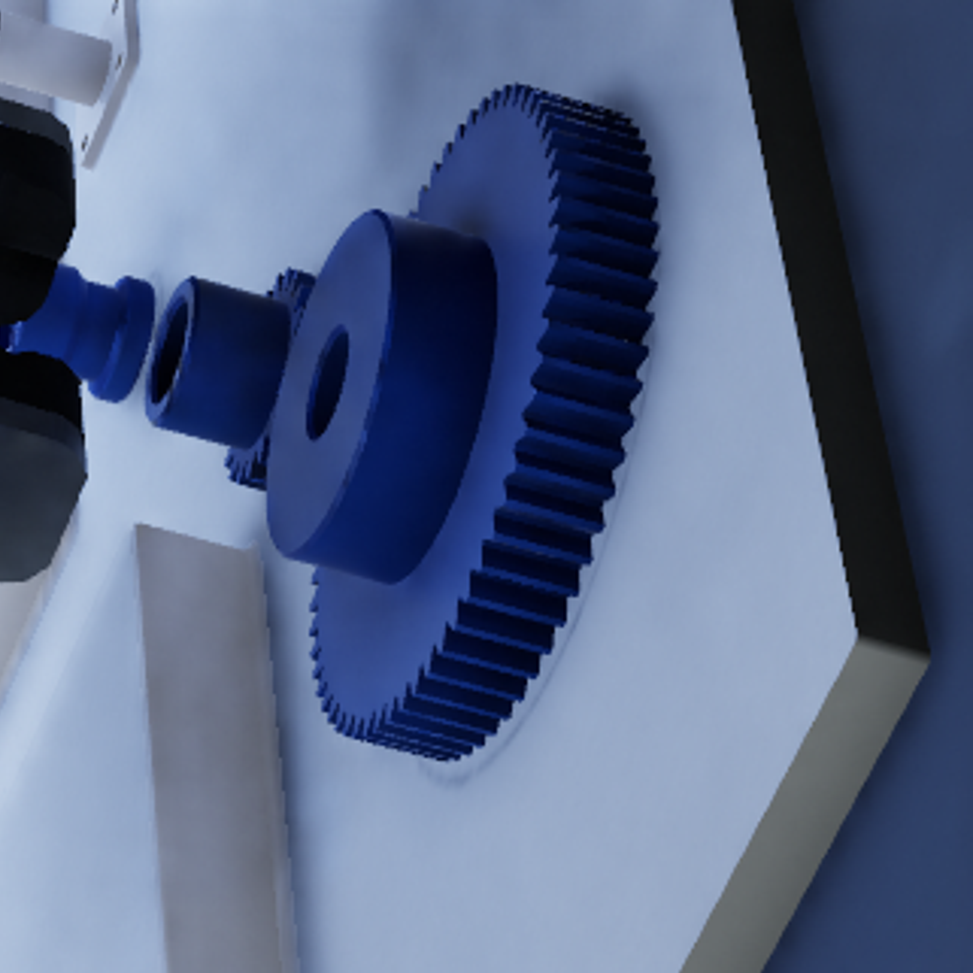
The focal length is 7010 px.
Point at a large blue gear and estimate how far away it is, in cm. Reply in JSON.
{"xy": [495, 468], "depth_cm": 62.4}
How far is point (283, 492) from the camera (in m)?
0.652
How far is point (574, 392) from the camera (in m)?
0.621
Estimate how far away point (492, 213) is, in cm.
64.4
